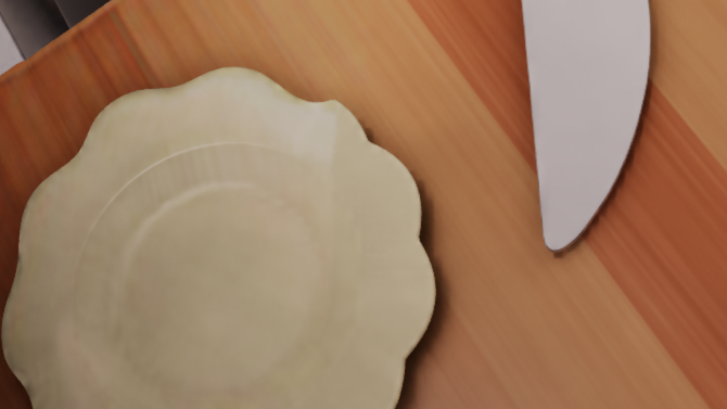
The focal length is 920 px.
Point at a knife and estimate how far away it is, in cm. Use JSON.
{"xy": [597, 89], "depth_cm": 18.7}
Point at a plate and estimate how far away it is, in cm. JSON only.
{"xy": [142, 317], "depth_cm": 20.0}
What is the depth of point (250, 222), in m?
0.200
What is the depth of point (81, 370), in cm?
19.6
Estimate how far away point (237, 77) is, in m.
0.202
